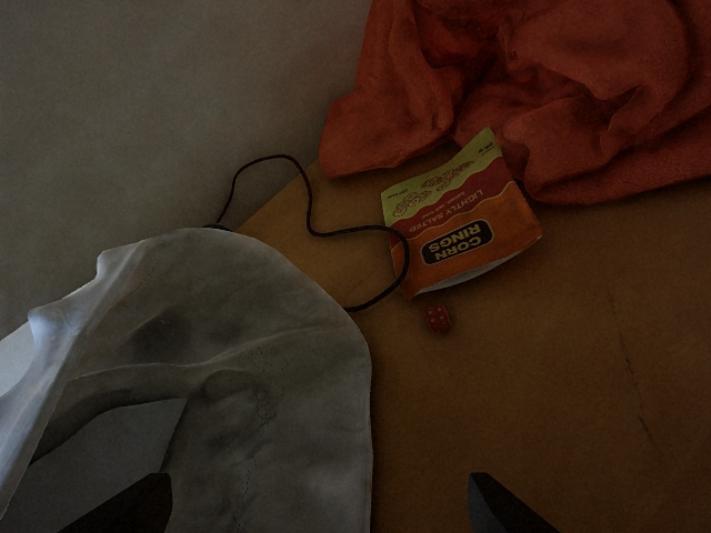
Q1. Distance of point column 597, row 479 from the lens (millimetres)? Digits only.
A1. 230

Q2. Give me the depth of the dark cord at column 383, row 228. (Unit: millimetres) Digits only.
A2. 372

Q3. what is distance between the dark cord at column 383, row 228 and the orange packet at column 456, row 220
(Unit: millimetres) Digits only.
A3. 68

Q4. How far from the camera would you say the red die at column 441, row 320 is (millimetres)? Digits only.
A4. 305

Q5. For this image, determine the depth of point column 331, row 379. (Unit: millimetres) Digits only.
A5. 321

